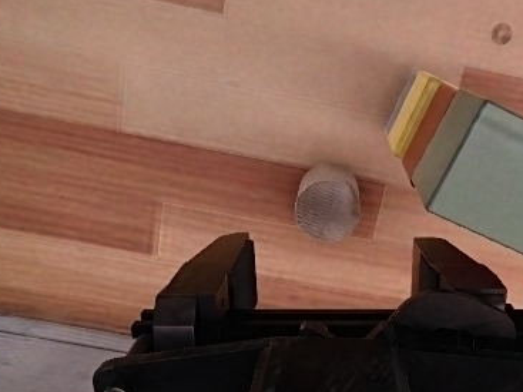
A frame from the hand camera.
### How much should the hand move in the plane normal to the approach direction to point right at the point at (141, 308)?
4.0 inches left and 2.4 inches down

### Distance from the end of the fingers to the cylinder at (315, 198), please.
2.4 inches

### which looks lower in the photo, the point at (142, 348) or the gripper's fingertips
the point at (142, 348)

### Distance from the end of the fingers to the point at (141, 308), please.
5.9 inches

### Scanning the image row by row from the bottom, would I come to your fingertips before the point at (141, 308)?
no

